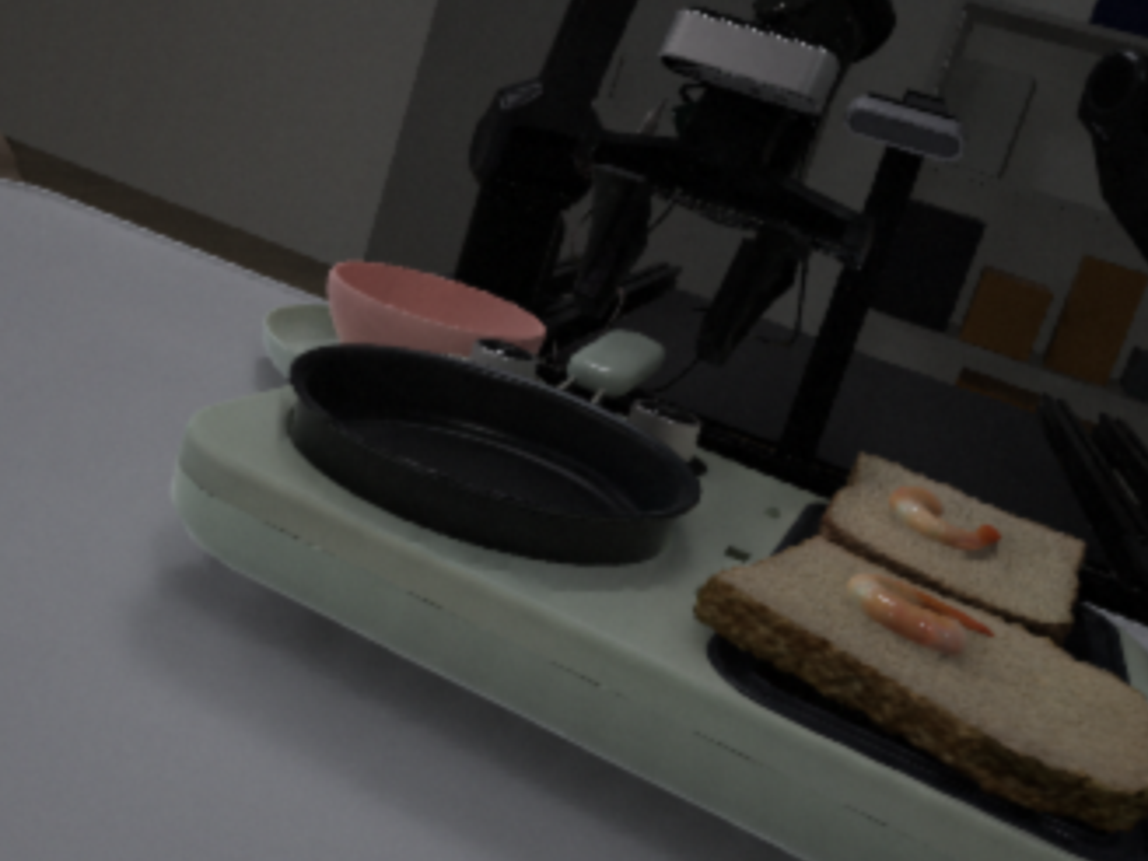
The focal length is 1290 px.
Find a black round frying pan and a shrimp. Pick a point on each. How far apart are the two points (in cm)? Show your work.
Black round frying pan: pixel (498, 477), depth ≈ 52.8 cm
Shrimp: pixel (897, 603), depth ≈ 40.6 cm
Offset in the image plane ≈ 12.7 cm
Depth offset = 52.8 - 40.6 = 12.2 cm
Straight-line distance = √(offset in the image plane² + depth offset²) = √(12.7² + 12.2²) = 17.6 cm
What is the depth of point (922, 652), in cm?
39.7
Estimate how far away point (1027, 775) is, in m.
0.349
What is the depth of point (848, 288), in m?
1.027
